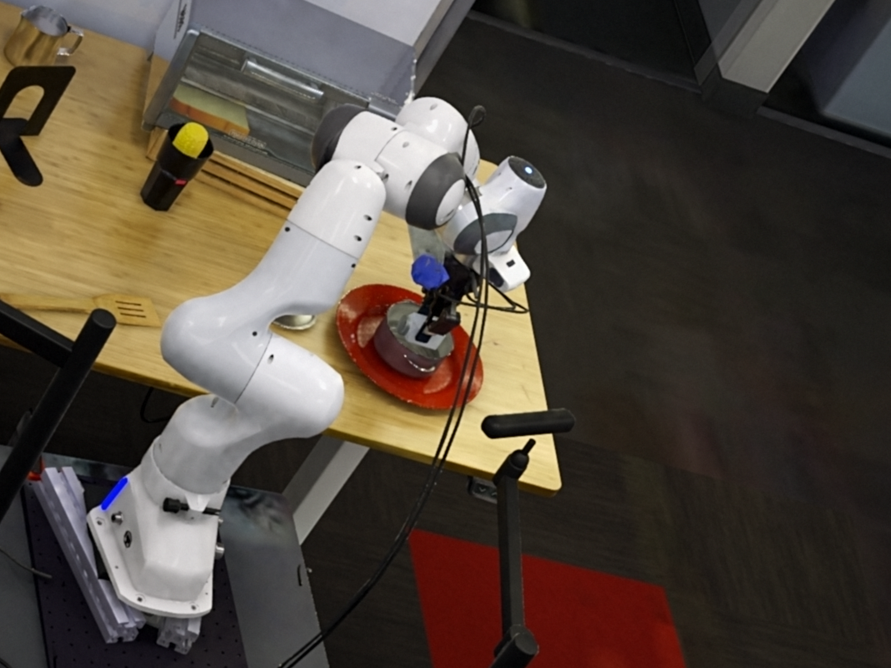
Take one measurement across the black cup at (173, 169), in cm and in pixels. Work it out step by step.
Physical span: about 6.5 cm
Endpoints: (155, 157), (191, 180)
Span in the image = sqrt((191 - 155)^2 + (180 - 157)^2) = 43 px
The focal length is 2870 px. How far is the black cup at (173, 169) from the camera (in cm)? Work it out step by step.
Depth = focal length * physical span / span in the image = 2870 * 6.5 / 43 = 433.8 cm
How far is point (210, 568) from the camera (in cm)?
387.3
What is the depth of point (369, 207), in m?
3.72
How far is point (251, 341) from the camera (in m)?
3.72
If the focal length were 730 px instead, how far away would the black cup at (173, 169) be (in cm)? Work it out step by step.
Depth = focal length * physical span / span in the image = 730 * 6.5 / 43 = 110.3 cm
